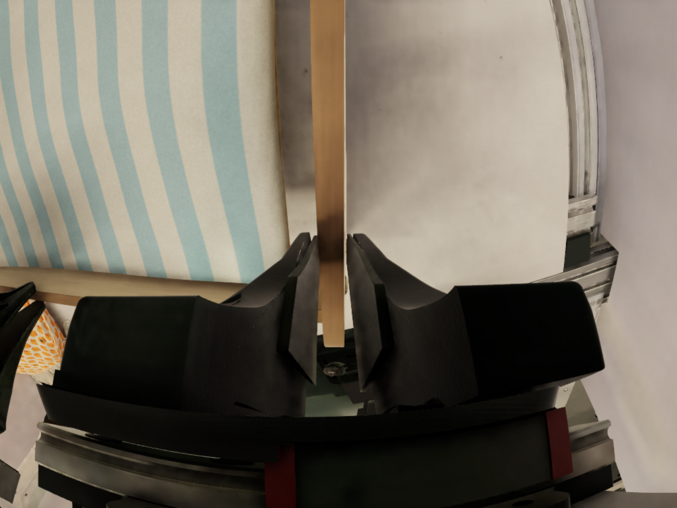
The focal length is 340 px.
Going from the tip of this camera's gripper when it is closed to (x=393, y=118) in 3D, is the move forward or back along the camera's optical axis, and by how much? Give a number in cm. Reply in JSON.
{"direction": "forward", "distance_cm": 11.7}

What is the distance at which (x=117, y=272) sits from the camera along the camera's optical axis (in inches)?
8.91

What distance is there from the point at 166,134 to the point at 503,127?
26.1cm

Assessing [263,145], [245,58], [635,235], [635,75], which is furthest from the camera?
[635,235]

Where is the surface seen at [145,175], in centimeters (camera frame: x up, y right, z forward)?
(4.7, -11.6, 17.7)

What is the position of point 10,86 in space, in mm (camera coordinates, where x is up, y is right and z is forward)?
(127, -250, 145)

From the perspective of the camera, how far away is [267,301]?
0.228 ft

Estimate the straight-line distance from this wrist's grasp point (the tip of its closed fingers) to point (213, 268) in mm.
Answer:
109

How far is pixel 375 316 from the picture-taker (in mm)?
81

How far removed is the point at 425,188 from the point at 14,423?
1.007 m

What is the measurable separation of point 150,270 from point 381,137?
0.693ft

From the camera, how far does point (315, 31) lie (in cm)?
9.8

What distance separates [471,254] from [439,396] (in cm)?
31.8

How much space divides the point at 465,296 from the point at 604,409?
0.619 metres

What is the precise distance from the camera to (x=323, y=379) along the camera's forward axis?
1.492 feet

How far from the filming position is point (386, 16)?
0.694 feet

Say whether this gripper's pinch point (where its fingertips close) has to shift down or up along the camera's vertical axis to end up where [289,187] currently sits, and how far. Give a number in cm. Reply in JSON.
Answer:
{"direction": "up", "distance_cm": 5.0}

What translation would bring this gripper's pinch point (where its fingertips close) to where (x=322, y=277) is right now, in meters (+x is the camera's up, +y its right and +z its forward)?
(-0.021, -0.005, 0.016)

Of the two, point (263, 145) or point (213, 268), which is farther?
point (213, 268)

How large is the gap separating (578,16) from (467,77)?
146mm

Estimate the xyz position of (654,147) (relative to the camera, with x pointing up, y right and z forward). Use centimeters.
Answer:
(10.3, 30.6, 21.2)

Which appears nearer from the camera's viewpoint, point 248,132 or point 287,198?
point 248,132

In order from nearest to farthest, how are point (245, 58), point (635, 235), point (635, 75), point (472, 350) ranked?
point (472, 350) → point (245, 58) → point (635, 75) → point (635, 235)

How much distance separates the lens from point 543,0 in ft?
0.616

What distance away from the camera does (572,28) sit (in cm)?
20.9

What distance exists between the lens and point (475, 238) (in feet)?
1.061

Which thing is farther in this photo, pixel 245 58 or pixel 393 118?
pixel 393 118
